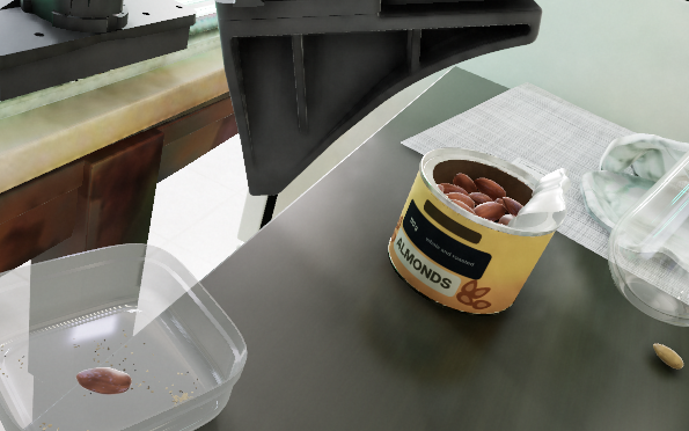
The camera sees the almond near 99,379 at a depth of 23.7 cm.
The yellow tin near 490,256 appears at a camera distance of 33.1 cm.
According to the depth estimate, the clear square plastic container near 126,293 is 28.6 cm from the camera.
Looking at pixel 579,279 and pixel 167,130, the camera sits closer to pixel 579,279.
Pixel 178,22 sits 48.7 cm from the camera.
